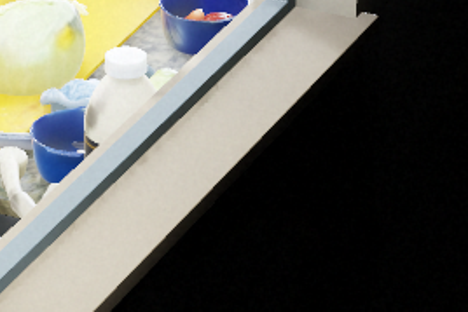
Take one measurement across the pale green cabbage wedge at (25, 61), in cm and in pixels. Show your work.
Physical size ~ 11.1 cm
Edges: (25, 1), (25, 95)
Size in the image = 95 - 1 = 94 px
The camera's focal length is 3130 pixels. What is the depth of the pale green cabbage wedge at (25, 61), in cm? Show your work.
Distance from the camera = focal length * physical size / size in the image = 3130 * 11.1 / 94 = 369.6 cm
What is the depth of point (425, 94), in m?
3.676
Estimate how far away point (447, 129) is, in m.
3.781
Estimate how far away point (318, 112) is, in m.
3.353
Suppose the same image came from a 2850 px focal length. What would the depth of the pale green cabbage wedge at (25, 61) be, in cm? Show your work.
Distance from the camera = focal length * physical size / size in the image = 2850 * 11.1 / 94 = 336.5 cm
